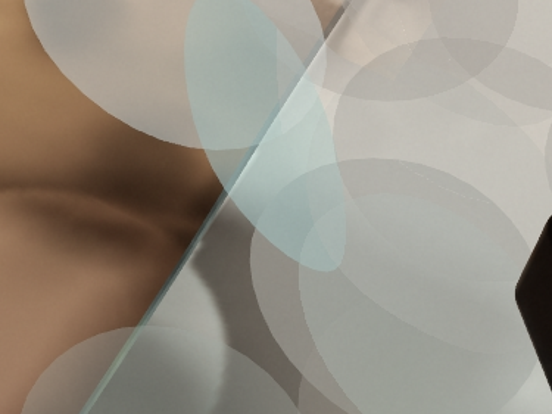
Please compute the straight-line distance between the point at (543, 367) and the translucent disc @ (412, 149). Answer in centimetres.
Roughly 13.0cm in a straight line.
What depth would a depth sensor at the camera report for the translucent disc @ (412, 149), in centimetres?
54.5cm, roughly.
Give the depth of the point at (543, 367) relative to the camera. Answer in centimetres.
That's 42.1cm.
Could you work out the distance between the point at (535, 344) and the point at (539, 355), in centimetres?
That's roughly 0.2cm.
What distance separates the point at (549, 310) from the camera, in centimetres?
41.7cm or so.
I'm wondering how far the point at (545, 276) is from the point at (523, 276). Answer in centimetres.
Approximately 0.8cm.
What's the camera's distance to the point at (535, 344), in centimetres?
The point at (535, 344) sits about 42.3cm away.
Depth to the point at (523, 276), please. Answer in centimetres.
About 42.5cm.
